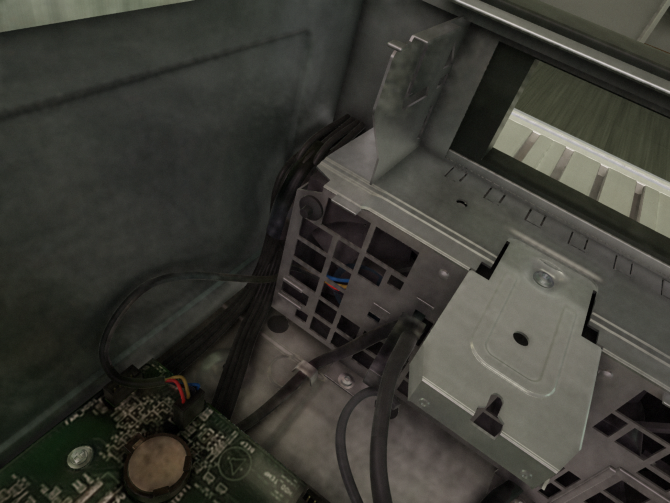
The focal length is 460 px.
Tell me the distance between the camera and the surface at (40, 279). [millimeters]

132

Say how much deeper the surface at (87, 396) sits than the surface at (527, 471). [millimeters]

62

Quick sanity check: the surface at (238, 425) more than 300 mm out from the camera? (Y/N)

N

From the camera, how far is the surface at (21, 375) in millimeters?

148

